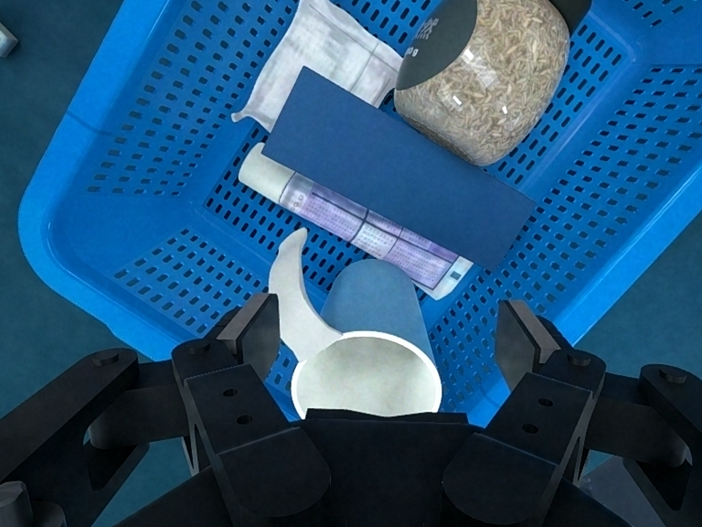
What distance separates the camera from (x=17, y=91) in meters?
0.329

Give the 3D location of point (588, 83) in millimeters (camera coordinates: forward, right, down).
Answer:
(287, 156, -118)

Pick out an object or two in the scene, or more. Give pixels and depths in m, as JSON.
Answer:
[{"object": "dark blue box", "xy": [352, 138], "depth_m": 0.264}]

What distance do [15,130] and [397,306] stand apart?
0.975ft

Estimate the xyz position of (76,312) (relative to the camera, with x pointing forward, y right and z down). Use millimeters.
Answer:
(368, -212, 38)

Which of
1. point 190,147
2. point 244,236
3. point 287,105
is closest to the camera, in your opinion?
point 287,105

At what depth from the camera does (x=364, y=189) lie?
0.273m

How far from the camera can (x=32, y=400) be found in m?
0.090

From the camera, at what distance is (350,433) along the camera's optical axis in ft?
0.264

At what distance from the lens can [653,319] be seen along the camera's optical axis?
1.070ft

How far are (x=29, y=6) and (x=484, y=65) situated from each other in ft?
0.989

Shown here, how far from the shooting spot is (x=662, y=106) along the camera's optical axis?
24.7cm

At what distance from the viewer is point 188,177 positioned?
311 millimetres

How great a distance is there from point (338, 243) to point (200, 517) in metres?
0.270

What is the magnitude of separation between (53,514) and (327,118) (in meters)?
0.226

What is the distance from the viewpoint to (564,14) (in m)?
0.222

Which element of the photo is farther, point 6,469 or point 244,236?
point 244,236

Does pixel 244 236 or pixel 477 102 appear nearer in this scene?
pixel 477 102
